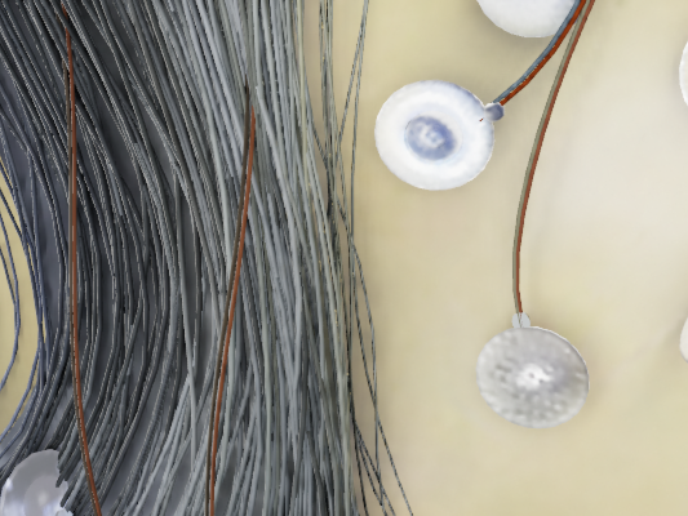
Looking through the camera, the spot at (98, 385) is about 5.7 inches away.
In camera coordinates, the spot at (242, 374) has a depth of 5.2 inches.
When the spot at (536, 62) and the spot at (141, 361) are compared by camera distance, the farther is the spot at (141, 361).
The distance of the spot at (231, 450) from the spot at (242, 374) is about 0.5 inches.
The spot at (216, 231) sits 4.9 inches from the camera.
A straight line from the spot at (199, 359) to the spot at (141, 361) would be 0.4 inches long.
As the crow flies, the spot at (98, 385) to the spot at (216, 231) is 1.5 inches.
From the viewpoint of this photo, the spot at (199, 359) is 5.3 inches away.
